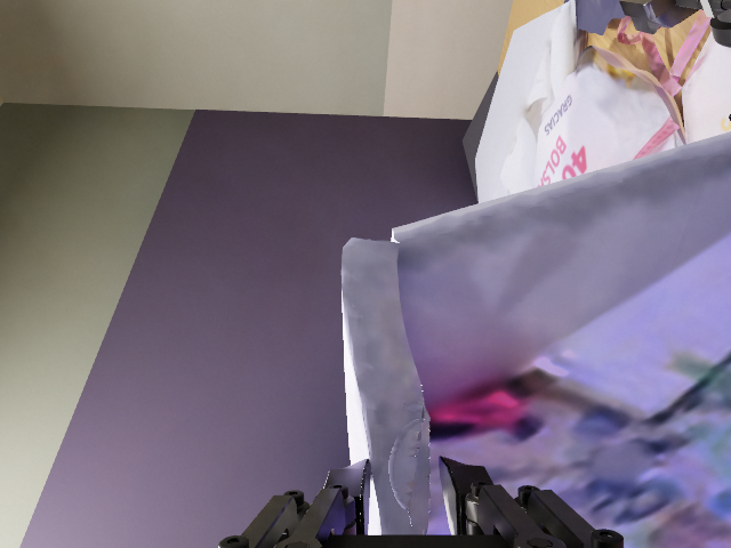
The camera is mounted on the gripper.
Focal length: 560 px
Q1. please estimate depth for the pink strap at pixel (653, 57)
A1. About 29 inches

Q2. how far the pink strap at pixel (653, 57) from the surface at (729, 305)
A2. About 23 inches

Q3. Can you tell if the surface at (374, 293) is more than 17 inches away from the camera?
A3. No

Q4. Which of the surface at (417, 478) and the surface at (704, 61) is at the front, depth-wise?
A4. The surface at (417, 478)

Q5. Measure how far the surface at (380, 531) and the surface at (417, 478) are from each other.
A5. About 1 inch

Q6. What's the camera depth reading for the surface at (380, 531)?
A6. About 8 inches

